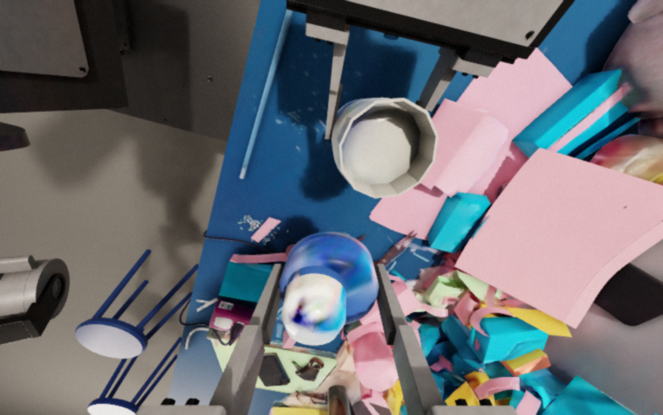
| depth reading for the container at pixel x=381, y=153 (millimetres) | 131 |
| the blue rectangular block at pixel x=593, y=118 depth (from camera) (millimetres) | 256 |
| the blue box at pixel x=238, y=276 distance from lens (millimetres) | 366 |
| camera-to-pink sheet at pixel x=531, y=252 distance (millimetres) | 307 |
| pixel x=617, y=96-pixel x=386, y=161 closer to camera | pixel x=386, y=161 |
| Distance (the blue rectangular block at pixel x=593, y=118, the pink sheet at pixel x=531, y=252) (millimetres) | 186 |
